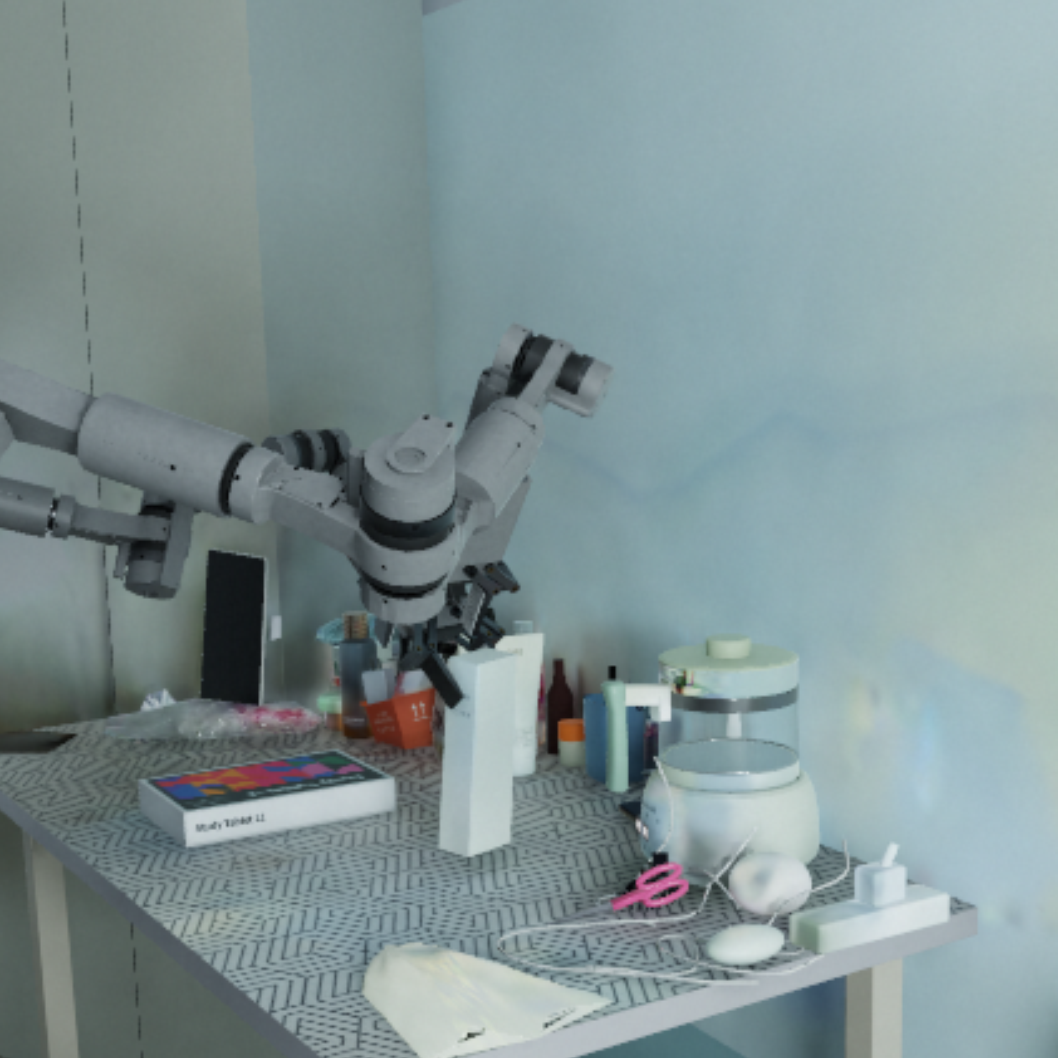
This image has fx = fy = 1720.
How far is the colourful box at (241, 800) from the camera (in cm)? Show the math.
True span ≈ 29.1 cm
Edges: (146, 816), (393, 777)
Apparent span = √((393 − 146)² + (816 − 777)²) = 250 px
Depth = focal length × true span ÷ apparent span = 1720 × 29.1 ÷ 250 = 200.2 cm
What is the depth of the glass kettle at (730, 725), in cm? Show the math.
True span ≈ 19.3 cm
Edges: (608, 728), (798, 724)
Apparent span = √((798 − 608)² + (728 − 724)²) = 190 px
Depth = focal length × true span ÷ apparent span = 1720 × 19.3 ÷ 190 = 174.7 cm
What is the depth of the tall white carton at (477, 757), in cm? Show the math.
True span ≈ 21.5 cm
Edges: (474, 854), (481, 648)
Apparent span = √((481 − 474)² + (854 − 648)²) = 206 px
Depth = focal length × true span ÷ apparent span = 1720 × 21.5 ÷ 206 = 179.5 cm
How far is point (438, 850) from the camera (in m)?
1.876
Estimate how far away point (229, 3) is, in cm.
235.2
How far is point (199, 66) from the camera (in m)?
2.410
